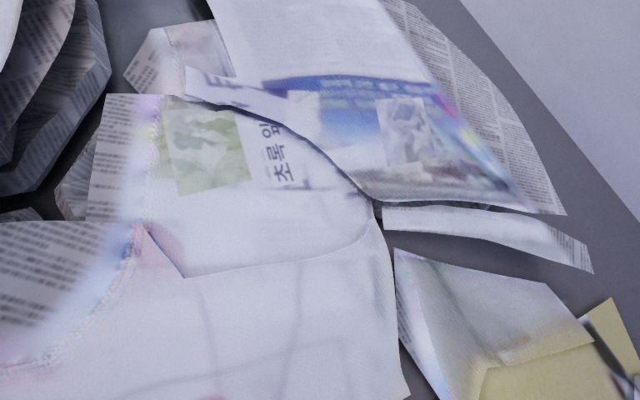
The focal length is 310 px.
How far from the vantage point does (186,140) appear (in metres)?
0.205

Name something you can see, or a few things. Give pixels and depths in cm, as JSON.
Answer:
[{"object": "newspaper scrap", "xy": [470, 307], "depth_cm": 26.5}]

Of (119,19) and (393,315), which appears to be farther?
(119,19)

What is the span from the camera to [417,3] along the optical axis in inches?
17.08

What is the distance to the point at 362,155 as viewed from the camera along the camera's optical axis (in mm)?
246

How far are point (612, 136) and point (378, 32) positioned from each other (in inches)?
14.08

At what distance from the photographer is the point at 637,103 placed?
380 millimetres

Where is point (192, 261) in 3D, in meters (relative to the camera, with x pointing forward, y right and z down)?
(0.174, -0.071, 0.034)

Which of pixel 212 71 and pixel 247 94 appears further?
pixel 212 71

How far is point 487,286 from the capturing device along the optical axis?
0.922ft

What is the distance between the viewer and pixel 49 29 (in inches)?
6.93

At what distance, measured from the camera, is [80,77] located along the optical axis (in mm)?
196

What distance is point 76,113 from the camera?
7.66 inches

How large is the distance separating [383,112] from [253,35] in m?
0.131

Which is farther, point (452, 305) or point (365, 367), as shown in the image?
point (452, 305)

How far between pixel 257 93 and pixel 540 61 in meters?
0.423

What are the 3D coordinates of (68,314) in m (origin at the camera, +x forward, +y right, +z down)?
(0.141, -0.114, 0.052)

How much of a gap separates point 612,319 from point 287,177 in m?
0.367
